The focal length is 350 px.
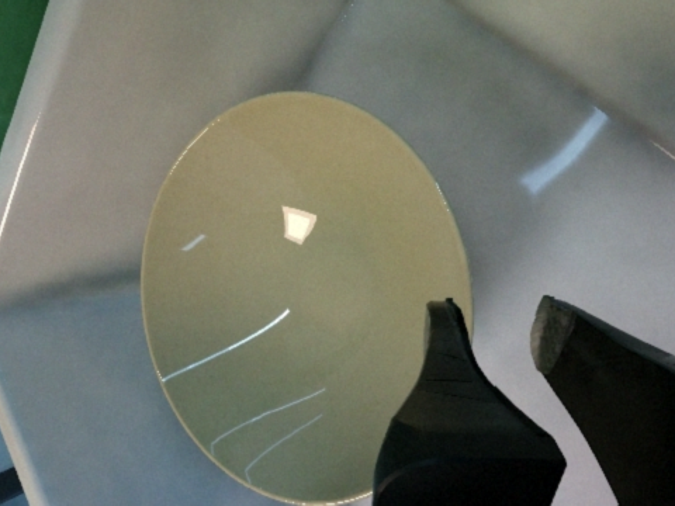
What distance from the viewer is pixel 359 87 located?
258mm

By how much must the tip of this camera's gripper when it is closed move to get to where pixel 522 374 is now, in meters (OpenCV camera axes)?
(0.058, 0.051, 0.087)

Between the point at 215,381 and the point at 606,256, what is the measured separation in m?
0.257

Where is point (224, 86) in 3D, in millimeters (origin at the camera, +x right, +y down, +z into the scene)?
(-78, -117, 252)

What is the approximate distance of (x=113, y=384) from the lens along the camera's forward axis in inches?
10.68

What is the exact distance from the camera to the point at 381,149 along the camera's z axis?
6.85 inches

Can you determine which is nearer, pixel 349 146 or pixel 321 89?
pixel 349 146

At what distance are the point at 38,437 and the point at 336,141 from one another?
253 mm

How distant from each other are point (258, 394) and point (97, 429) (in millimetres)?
106

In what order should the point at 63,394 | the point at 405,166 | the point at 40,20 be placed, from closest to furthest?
the point at 405,166, the point at 40,20, the point at 63,394

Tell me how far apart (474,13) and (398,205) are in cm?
13.1

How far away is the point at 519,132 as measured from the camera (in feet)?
0.668

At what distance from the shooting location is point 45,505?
0.208 m

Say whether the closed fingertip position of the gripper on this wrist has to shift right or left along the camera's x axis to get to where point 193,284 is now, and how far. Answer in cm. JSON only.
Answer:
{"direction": "left", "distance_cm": 15.9}

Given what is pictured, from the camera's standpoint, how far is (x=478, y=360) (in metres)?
0.218

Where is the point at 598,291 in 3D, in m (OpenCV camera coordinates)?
(0.145, 0.021, 0.185)

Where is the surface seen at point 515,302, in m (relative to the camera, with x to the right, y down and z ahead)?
(0.109, 0.030, 0.207)

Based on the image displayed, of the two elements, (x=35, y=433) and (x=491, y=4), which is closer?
(x=491, y=4)

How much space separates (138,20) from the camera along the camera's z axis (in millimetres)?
199

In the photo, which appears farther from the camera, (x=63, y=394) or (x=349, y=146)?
(x=63, y=394)

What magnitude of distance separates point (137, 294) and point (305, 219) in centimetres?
18.6

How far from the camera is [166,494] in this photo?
0.238 m

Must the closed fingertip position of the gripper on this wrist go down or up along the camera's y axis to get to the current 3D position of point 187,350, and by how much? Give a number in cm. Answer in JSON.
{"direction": "down", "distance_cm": 4.6}

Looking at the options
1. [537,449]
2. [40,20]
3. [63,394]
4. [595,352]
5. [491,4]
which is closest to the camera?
[537,449]

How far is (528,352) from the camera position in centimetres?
20.3

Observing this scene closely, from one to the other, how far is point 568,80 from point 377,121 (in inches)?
4.80

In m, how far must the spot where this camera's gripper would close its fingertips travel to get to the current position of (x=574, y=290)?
0.109
